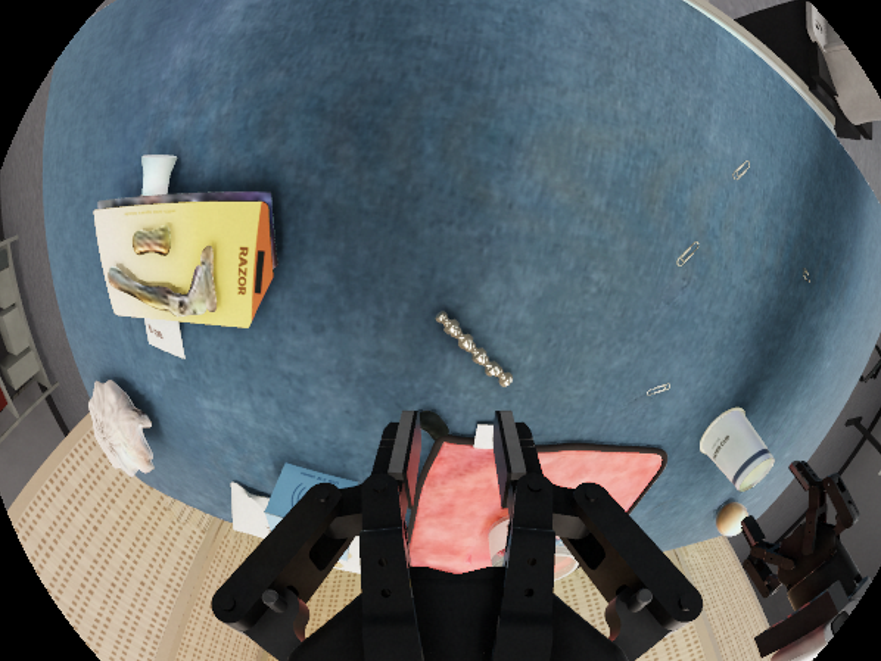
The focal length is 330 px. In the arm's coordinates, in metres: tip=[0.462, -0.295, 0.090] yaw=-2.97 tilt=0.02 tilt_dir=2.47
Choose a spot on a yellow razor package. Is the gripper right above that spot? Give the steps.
Yellow razor package: at (167, 246)
Where the gripper would land: (454, 323)
Gap right in the image ≈ -0.219 m
Gap up in the image ≈ 0.079 m
Image right, in the arm's axes = (cos(yaw), sin(yaw)) = (cos(-2.97), sin(-2.97)) = (-0.985, -0.171)
Image up, in the arm's axes = (-sin(yaw), cos(yaw)) = (0.171, -0.985)
Move = gap right × image right + gap up × image up = -0.219 × (-0.985, -0.171) + 0.079 × (0.171, -0.985) = (0.229, -0.040) m
New position = tip + move = (0.462, -0.295) + (0.229, -0.040) = (0.691, -0.335) m
Length of the move = √(0.229² + (-0.040)²) = 0.232 m
Lined up (within 0.02 m)? 0.232 ≥ 0.02, so no
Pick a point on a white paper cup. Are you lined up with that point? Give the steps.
White paper cup: at (725, 443)
Where the gripper would land: (454, 323)
Gap right in the image ≈ 0.312 m
Gap up in the image ≈ -0.142 m
Image right, in the arm's axes = (cos(yaw), sin(yaw)) = (cos(-2.97), sin(-2.97)) = (-0.985, -0.171)
Image up, in the arm's axes = (-sin(yaw), cos(yaw)) = (0.171, -0.985)
Move = gap right × image right + gap up × image up = 0.312 × (-0.985, -0.171) + (-0.142) × (0.171, -0.985) = (-0.332, 0.087) m
New position = tip + move = (0.462, -0.295) + (-0.332, 0.087) = (0.130, -0.208) m
Length of the move = √((-0.332)² + 0.087²) = 0.343 m
Lined up (within 0.02 m)? 0.343 ≥ 0.02, so no
